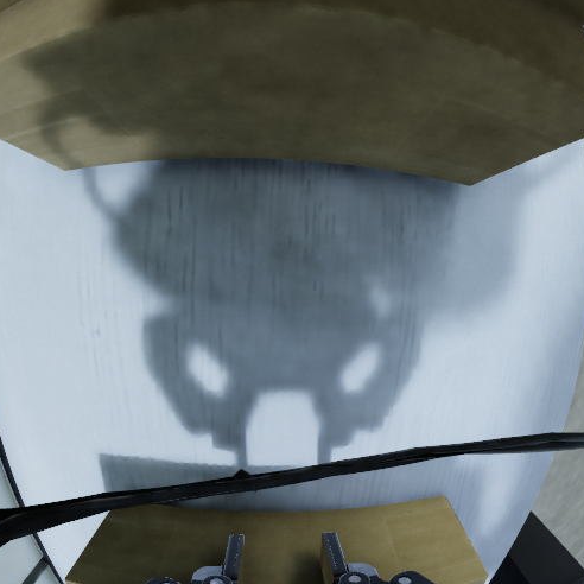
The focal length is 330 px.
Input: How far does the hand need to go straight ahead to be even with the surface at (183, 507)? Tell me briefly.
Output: Close to 40 mm.
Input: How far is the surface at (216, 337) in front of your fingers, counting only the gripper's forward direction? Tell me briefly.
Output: About 14 mm along the axis.
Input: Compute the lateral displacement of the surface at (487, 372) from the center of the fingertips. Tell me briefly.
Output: That's 124 mm right.
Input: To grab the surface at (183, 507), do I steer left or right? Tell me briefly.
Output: Left.
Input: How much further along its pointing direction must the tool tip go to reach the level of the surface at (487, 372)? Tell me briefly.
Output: Roughly 21 mm ahead of the tips.
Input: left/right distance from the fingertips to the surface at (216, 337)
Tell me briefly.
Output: Should be 33 mm left.
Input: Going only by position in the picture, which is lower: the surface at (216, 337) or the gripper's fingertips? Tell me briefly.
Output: In the picture, the gripper's fingertips appear lower than the surface at (216, 337).
